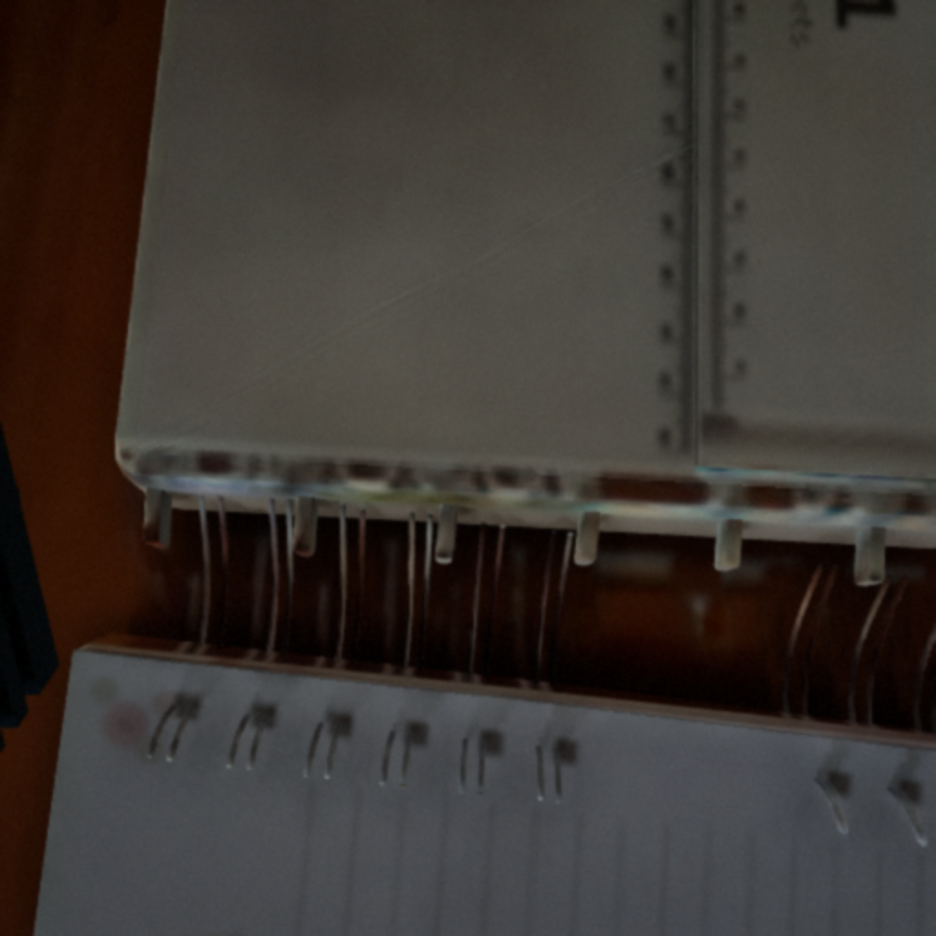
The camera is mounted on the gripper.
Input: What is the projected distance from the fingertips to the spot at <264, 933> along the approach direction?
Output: Roughly 53 millimeters.
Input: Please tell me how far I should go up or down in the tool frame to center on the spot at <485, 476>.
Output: 35 millimeters down.
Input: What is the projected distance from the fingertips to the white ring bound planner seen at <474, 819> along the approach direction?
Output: Roughly 64 millimeters.
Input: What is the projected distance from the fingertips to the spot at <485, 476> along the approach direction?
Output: Roughly 87 millimeters.
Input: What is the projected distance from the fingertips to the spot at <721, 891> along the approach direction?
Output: Roughly 60 millimeters.
